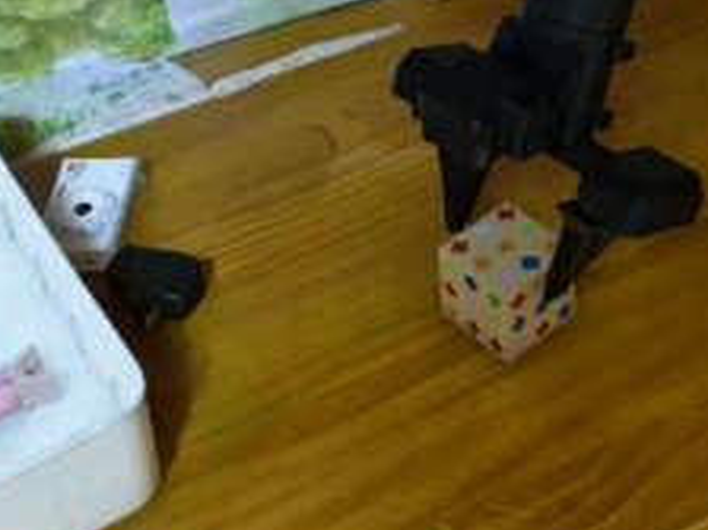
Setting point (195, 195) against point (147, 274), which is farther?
point (195, 195)

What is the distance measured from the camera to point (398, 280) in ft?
2.78

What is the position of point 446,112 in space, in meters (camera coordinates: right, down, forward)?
(0.046, -0.077, 0.678)

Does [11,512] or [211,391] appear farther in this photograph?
[211,391]

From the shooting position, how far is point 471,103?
0.68 metres

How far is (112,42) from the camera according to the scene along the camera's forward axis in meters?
1.05

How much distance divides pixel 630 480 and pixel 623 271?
6.10 inches

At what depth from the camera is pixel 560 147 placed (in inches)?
28.87

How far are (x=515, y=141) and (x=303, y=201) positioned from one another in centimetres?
27.4

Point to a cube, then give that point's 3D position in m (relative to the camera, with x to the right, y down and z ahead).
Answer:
(487,296), at (0.075, 0.018, 0.769)

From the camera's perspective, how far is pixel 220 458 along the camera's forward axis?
0.76 metres

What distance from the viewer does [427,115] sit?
693mm

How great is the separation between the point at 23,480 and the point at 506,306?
27.6cm

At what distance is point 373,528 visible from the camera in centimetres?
72.2

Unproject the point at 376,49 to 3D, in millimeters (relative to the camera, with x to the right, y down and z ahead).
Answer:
(17, -165, 1022)

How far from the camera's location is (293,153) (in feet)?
3.10

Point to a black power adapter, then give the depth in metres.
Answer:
(160, 290), 0.827 metres

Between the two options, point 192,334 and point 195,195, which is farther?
point 195,195

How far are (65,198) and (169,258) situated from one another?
0.10 meters
